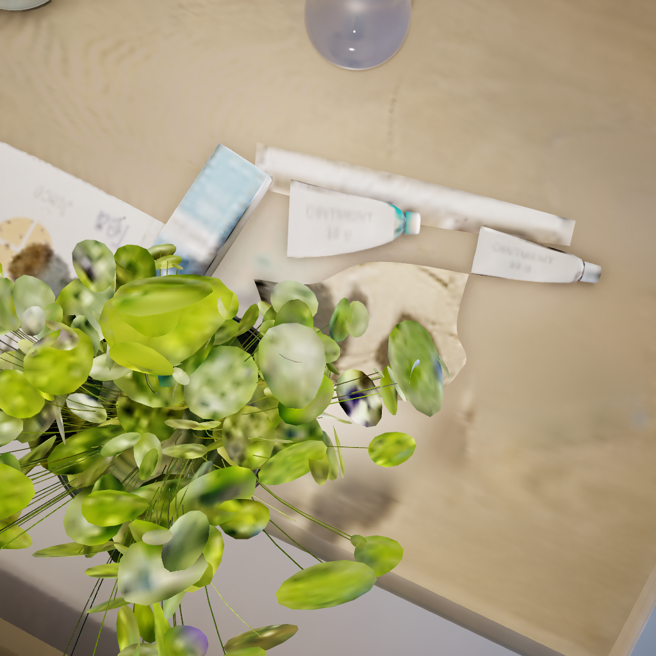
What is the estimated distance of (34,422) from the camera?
1.695 feet

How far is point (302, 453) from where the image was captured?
1.585 ft

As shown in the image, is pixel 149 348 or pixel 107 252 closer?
pixel 149 348

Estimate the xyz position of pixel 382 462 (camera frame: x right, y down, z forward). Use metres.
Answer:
(0.031, 0.076, 0.510)

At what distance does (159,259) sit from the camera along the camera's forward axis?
0.53 meters

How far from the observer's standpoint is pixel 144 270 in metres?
0.52

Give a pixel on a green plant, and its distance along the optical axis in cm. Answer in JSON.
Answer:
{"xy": [171, 442], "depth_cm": 58.8}

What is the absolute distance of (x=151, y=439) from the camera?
502mm

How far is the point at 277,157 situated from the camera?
683mm

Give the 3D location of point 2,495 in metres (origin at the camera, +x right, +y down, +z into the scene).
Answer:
(-0.164, 0.084, 0.455)

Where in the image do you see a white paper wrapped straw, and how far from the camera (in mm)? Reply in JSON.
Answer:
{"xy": [341, 175], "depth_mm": 683}

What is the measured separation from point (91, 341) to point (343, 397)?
14.0 centimetres

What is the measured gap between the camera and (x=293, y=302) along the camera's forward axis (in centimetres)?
46.3

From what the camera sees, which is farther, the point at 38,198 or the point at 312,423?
the point at 38,198

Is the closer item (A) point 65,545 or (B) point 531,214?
(A) point 65,545

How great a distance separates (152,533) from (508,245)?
39.1cm

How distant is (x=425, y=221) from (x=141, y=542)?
0.38m

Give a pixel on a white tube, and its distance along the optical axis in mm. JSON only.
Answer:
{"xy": [492, 246], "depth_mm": 680}

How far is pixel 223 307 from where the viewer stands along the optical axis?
16.19 inches

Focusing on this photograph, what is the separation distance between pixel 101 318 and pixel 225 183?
263mm
